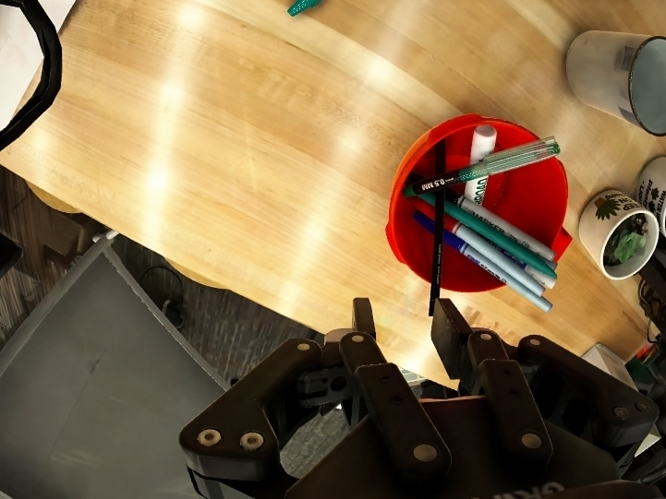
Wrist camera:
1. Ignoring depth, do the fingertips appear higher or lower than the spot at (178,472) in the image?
Higher
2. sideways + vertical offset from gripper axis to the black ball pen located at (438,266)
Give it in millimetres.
Right by 48 millimetres / down by 10 millimetres
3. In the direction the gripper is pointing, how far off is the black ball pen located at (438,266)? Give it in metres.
Roughly 0.100 metres
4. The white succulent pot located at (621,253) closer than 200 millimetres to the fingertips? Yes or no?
No
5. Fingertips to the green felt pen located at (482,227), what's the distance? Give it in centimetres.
Roughly 13.6 centimetres
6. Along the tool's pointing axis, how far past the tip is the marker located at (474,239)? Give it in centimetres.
Roughly 10.9 centimetres
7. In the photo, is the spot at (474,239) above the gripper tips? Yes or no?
Yes
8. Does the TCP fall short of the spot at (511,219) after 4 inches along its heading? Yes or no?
Yes
